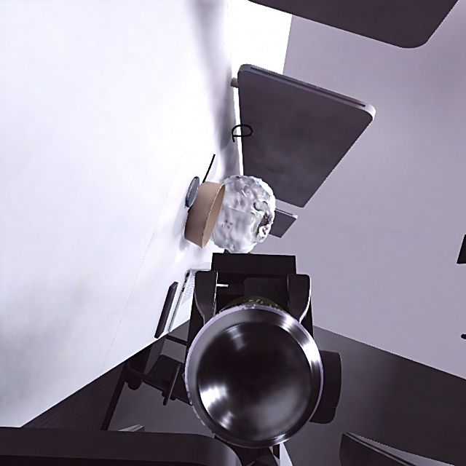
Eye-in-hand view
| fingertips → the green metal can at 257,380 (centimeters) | 2.5 |
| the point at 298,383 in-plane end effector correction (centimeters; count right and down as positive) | (2.2, -0.9) |
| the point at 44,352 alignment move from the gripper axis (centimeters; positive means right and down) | (-23.0, 17.5) |
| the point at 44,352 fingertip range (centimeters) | 38.7 |
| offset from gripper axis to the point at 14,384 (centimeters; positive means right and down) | (-23.9, 17.7) |
